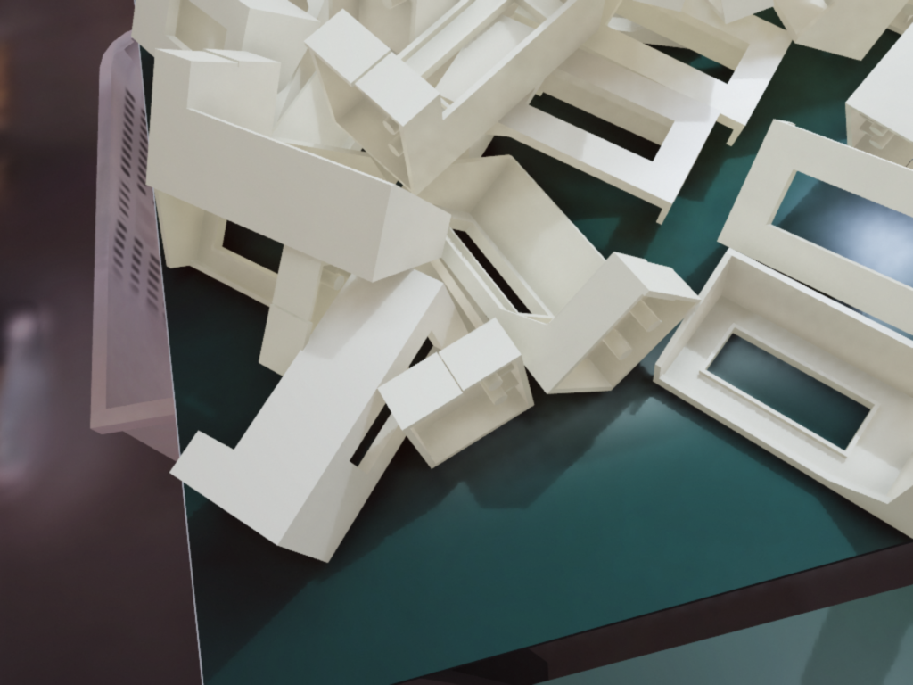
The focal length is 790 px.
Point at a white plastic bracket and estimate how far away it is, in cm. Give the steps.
Position in the image: (310, 516)
Endpoints: (244, 523), (414, 269)
Apparent size = sqrt((414 - 244)**2 + (523 - 269)**2) = 306 px
Physical size ~ 10.4 cm
Depth = focal length * physical size / apparent size = 790 * 10.4 / 306 = 26.8 cm
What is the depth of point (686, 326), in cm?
28.8
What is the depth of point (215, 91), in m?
0.287
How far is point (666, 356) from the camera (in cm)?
28.9
